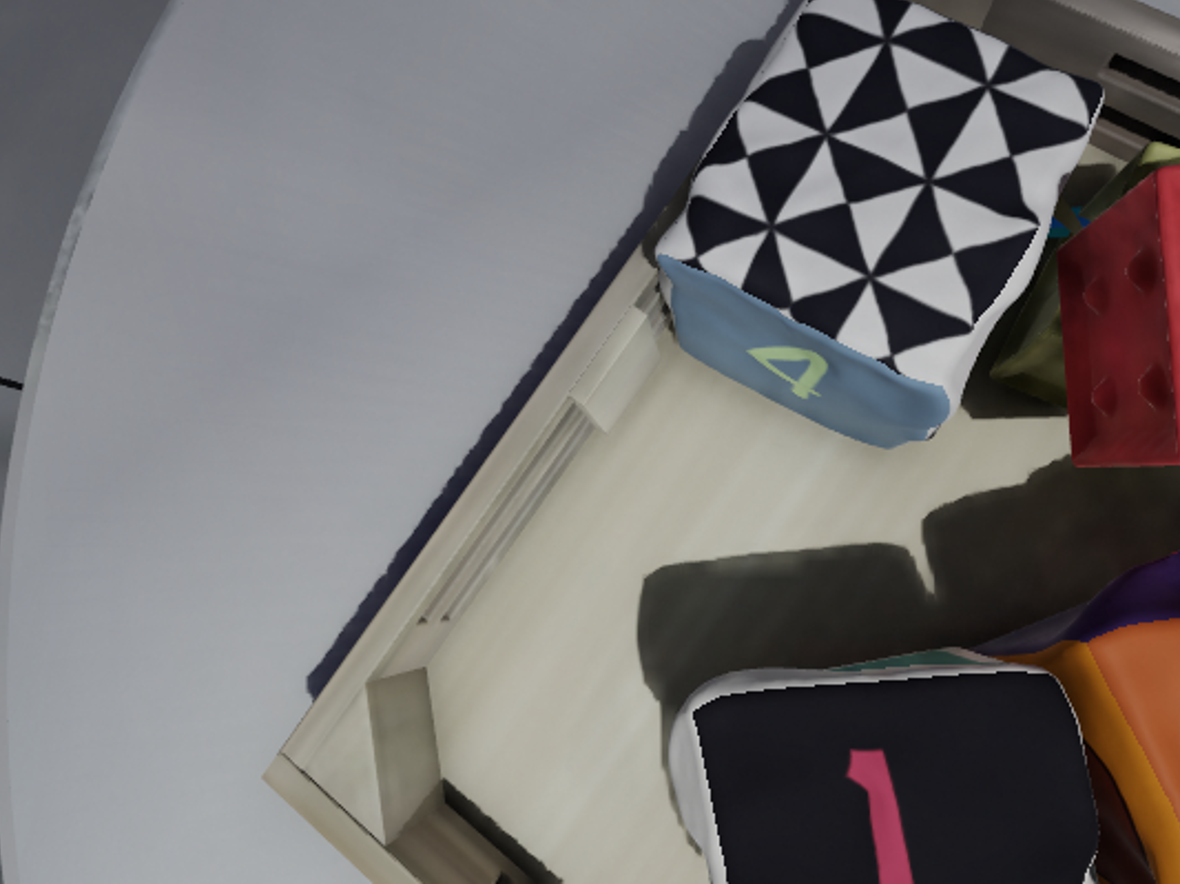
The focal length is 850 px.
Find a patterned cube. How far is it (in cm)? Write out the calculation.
Pixel: (822, 282)
Endpoints: (783, 407), (977, 29)
Apparent span = sqrt((977 - 783)**2 + (407 - 29)**2) = 425 px
Physical span ~ 10.3 cm
Distance from the camera = focal length * physical span / apparent span = 850 * 10.3 / 425 = 20.6 cm
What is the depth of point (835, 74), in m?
0.200
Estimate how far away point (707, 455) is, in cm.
27.0
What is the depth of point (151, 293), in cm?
32.9
